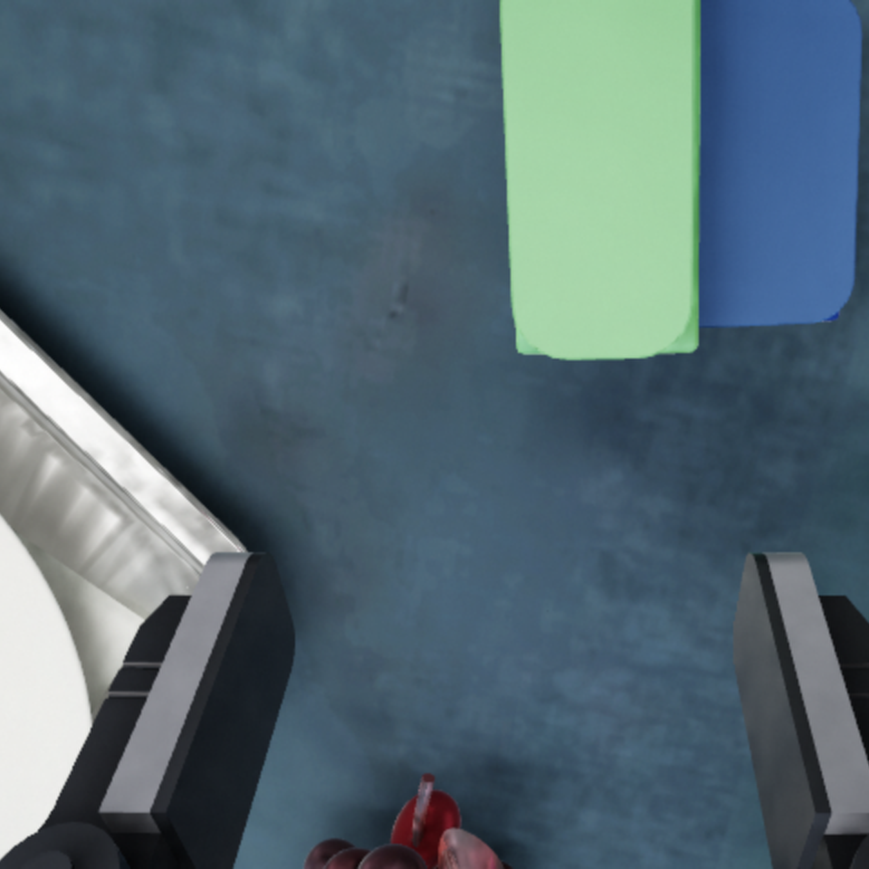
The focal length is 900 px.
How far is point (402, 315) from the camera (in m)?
0.237
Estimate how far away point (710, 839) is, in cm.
26.9
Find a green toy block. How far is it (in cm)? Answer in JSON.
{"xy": [572, 189], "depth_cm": 13.3}
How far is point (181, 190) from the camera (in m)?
0.232
